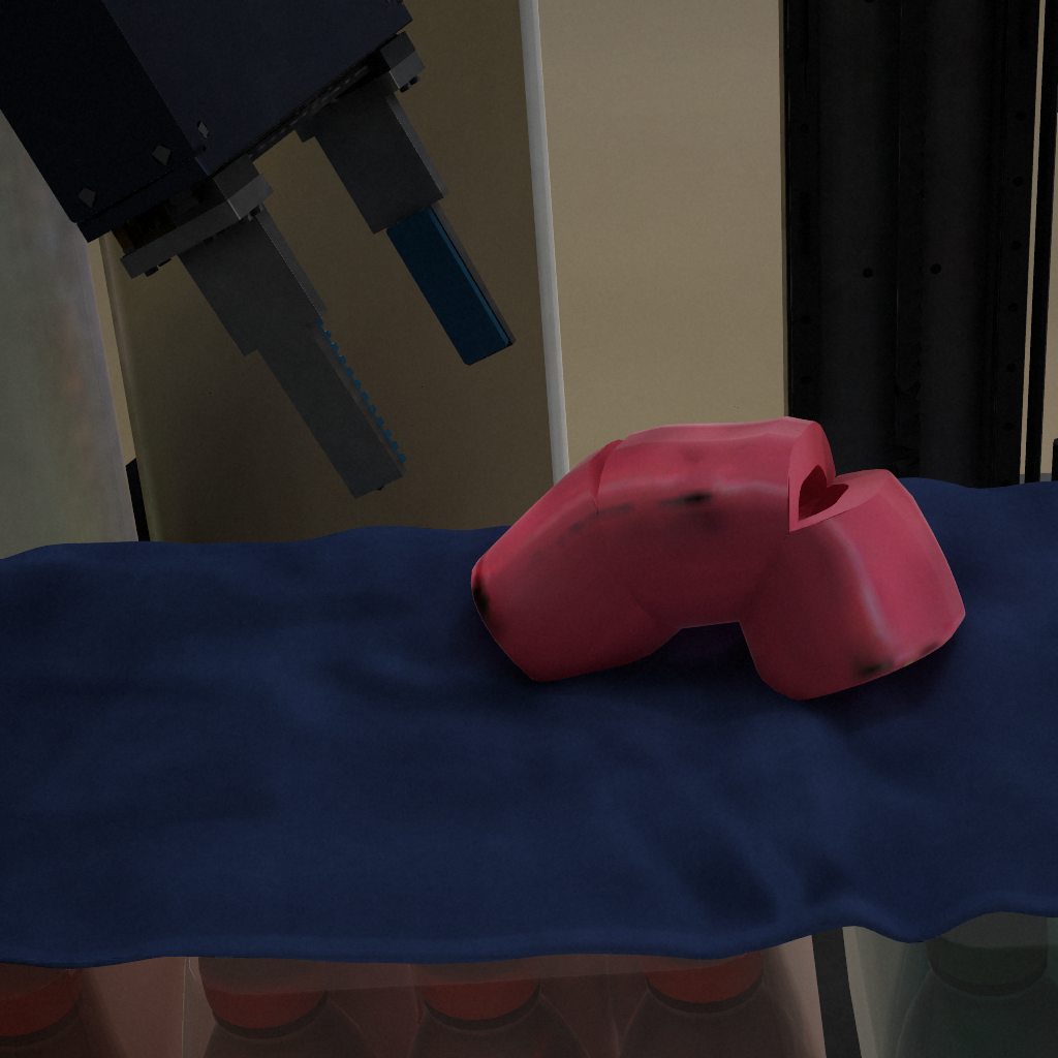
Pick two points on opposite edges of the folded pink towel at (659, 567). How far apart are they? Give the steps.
True size ~ 14.2 cm
Edges: (471, 580), (941, 548)
Apparent size = sqrt((941 - 471)**2 + (580 - 548)**2) = 471 px
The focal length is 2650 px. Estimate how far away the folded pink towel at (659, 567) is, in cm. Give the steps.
Depth = focal length * true size / apparent size = 2650 * 14.2 / 471 = 79.9 cm
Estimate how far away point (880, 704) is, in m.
0.78
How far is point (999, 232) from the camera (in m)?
1.52
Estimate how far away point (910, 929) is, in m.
0.71
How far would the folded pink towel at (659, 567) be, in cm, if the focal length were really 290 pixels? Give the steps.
Depth = focal length * true size / apparent size = 290 * 14.2 / 471 = 8.7 cm
